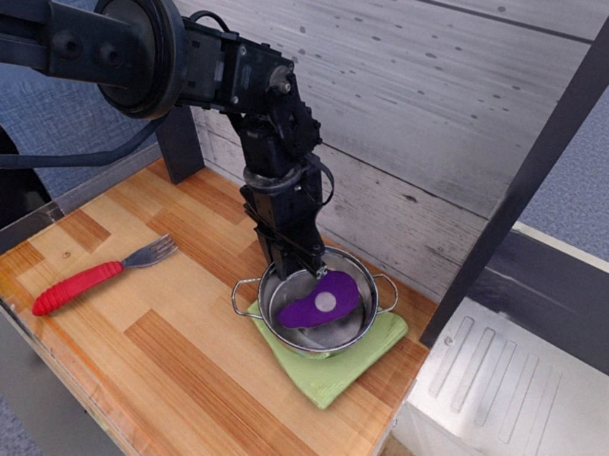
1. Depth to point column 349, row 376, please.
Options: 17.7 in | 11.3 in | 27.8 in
11.3 in
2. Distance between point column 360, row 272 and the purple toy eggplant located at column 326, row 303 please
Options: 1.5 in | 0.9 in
1.5 in
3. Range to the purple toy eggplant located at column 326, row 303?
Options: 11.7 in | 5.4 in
11.7 in
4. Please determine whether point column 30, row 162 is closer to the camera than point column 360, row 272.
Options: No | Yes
Yes
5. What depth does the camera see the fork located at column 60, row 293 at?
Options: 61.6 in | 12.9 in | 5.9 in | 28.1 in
12.9 in
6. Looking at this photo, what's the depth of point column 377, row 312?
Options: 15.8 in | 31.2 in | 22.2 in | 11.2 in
11.2 in
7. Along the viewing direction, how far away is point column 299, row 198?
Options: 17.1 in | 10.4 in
10.4 in
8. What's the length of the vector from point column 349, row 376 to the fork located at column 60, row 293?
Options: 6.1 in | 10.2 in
10.2 in
